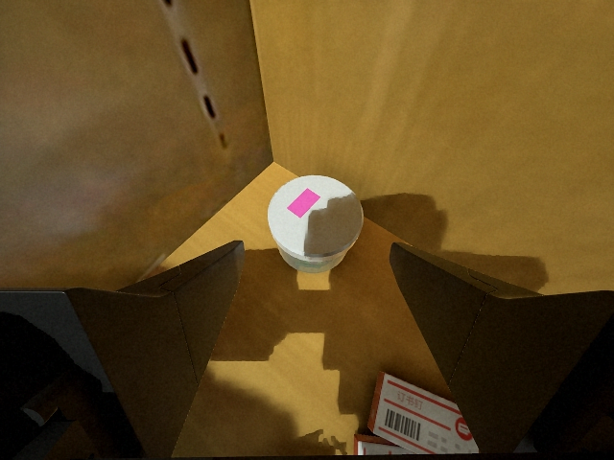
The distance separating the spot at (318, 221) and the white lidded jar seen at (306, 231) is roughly 9 millimeters.
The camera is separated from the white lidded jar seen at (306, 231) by 131 millimeters.
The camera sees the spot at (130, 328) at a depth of 45 millimeters.
